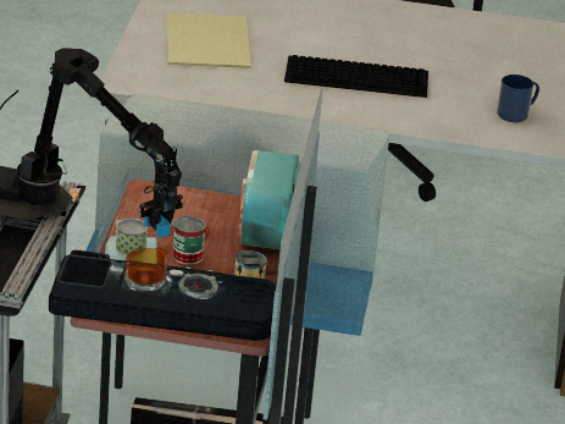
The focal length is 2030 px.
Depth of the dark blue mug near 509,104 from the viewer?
About 497 centimeters
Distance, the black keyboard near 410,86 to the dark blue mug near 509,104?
About 26 centimeters
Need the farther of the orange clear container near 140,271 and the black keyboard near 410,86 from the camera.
The black keyboard
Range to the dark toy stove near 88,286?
About 421 centimeters
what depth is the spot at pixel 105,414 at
About 497 centimeters
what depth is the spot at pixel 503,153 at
About 489 centimeters
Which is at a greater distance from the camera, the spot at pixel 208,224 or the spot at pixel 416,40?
The spot at pixel 416,40
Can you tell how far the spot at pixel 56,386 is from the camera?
About 484 centimeters
